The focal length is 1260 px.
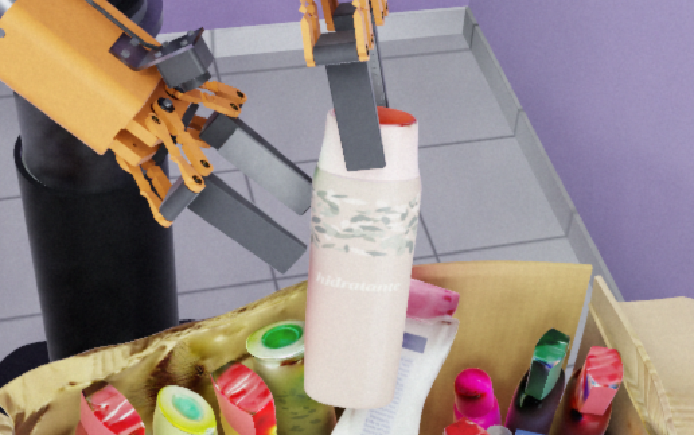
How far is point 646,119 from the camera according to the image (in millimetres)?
2268

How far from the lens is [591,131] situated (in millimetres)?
2520

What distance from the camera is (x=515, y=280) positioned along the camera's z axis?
2.978 ft

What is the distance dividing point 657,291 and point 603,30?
20.15 inches

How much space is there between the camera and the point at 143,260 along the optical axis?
1.39m

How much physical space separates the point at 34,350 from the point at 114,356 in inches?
43.39

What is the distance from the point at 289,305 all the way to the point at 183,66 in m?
0.24

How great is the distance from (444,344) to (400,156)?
20.6 centimetres

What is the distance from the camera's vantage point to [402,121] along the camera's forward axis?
689 mm

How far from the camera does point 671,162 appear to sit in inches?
86.28

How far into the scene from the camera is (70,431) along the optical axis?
87.9cm

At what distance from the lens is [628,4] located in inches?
89.57

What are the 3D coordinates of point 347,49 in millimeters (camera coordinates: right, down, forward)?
(0, -84, 633)

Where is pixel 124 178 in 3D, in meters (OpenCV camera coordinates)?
(-0.226, -0.040, 1.309)

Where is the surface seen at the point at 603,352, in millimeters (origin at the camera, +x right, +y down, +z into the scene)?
(178, 94, 868)

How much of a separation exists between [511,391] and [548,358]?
157 millimetres

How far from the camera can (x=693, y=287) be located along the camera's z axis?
2.17 meters
